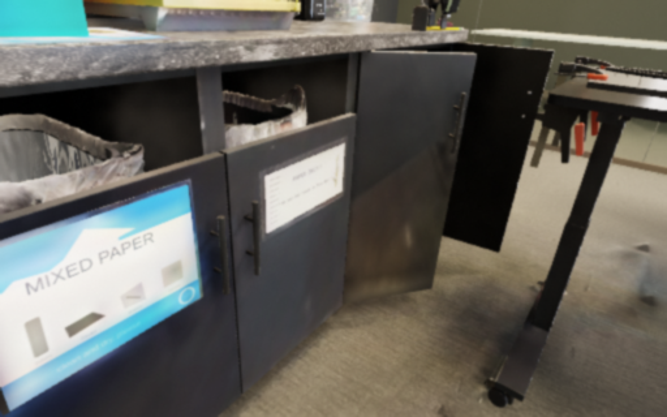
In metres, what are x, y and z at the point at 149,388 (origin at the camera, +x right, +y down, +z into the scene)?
(-0.312, 0.306, 0.700)

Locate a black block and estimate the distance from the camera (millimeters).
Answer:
(422, 12), 1060 millimeters

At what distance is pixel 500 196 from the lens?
1470mm

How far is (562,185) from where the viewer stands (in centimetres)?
246.6

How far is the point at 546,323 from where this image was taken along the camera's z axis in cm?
118.6

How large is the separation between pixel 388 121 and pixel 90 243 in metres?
0.708

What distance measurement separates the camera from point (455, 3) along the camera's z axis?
1124mm

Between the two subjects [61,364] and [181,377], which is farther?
[181,377]

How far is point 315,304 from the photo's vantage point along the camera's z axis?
109.6 cm

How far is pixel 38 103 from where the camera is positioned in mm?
948

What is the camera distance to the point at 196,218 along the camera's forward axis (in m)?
0.673

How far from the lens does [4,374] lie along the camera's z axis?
500 millimetres

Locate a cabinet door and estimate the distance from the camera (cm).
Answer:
(282, 259), 90.6 cm

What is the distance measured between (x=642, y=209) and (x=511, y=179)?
1.314 m

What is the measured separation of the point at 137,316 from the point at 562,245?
101.3 centimetres

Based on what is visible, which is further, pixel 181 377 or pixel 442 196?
pixel 442 196

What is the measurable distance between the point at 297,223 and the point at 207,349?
1.025 ft

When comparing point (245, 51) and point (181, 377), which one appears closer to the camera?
point (245, 51)

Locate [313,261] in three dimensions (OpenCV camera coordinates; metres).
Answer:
(-0.050, 0.130, 1.018)
